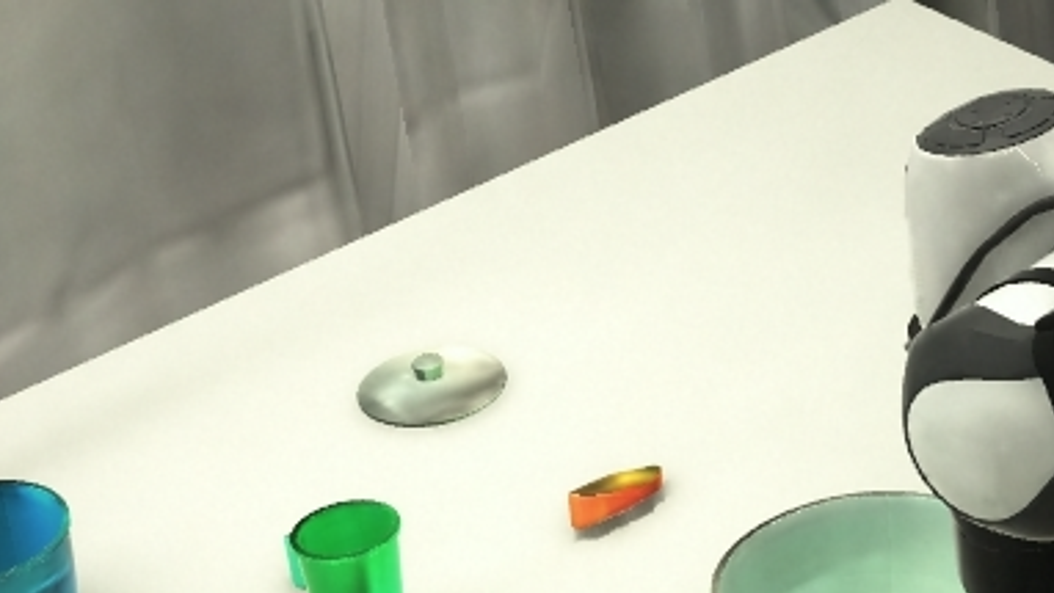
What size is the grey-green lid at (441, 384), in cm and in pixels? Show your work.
Physical size ≈ 8.9 cm
Endpoints: (359, 401), (504, 372)
Size in the image = √((504 - 359)² + (401 - 372)²) = 148 px
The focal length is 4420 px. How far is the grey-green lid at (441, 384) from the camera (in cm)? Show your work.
Distance from the camera = focal length × physical size / size in the image = 4420 × 8.9 / 148 = 265.8 cm
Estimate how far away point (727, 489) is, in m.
2.529
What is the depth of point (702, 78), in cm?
323.0
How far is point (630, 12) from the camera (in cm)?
322.8
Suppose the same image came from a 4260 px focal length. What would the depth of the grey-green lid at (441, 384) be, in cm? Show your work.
Distance from the camera = focal length × physical size / size in the image = 4260 × 8.9 / 148 = 256.2 cm
